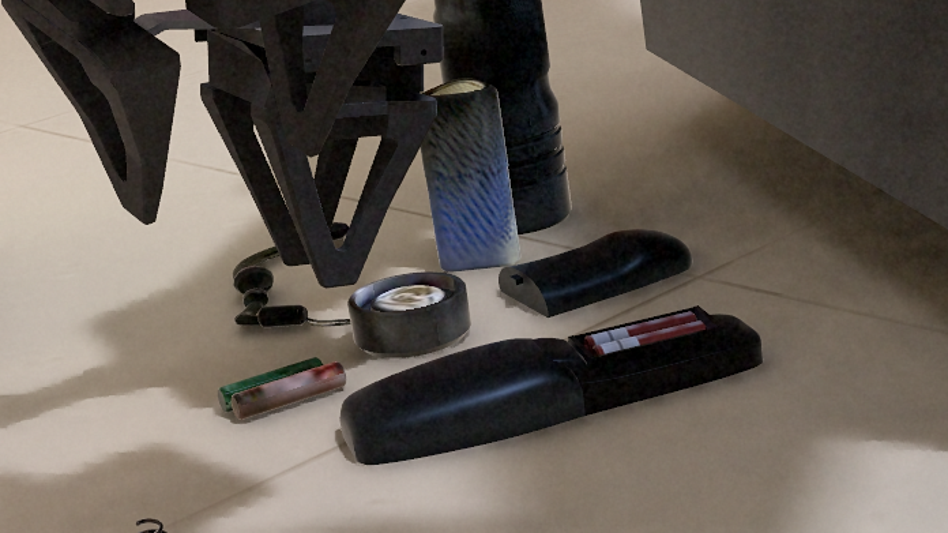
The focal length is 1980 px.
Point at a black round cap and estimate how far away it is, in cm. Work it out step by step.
Position in the image: (386, 310)
Edges: (351, 324), (468, 305)
Size in the image = sqrt((468 - 351)**2 + (324 - 305)**2) = 119 px
Real size ~ 4.8 cm
Distance from the camera = focal length * real size / size in the image = 1980 * 4.8 / 119 = 79.9 cm
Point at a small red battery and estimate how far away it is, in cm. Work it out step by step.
Position in the image: (323, 382)
Edges: (233, 408), (345, 372)
Size in the image = sqrt((345 - 233)**2 + (408 - 372)**2) = 118 px
Real size ~ 4.6 cm
Distance from the camera = focal length * real size / size in the image = 1980 * 4.6 / 118 = 77.2 cm
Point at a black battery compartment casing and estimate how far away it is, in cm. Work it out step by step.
Position in the image: (610, 371)
Edges: (341, 430), (751, 327)
Size in the image = sqrt((751 - 341)**2 + (430 - 327)**2) = 423 px
Real size ~ 16.0 cm
Distance from the camera = focal length * real size / size in the image = 1980 * 16.0 / 423 = 74.9 cm
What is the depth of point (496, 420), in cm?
70.7
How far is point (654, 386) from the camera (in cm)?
72.7
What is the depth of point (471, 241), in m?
0.888
